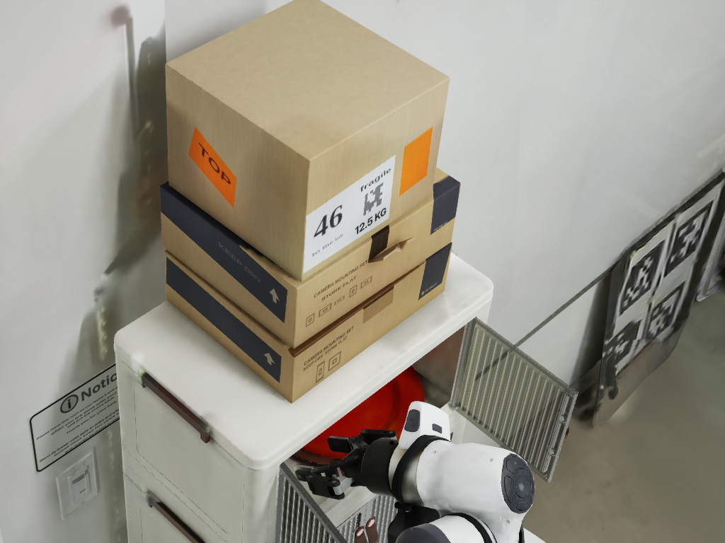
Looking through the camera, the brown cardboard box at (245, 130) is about 4.9 feet away.
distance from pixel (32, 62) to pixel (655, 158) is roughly 6.6 feet
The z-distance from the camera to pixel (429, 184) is 5.5 feet.
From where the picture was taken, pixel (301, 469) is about 5.9 feet away.
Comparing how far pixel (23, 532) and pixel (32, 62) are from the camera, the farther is pixel (23, 532).
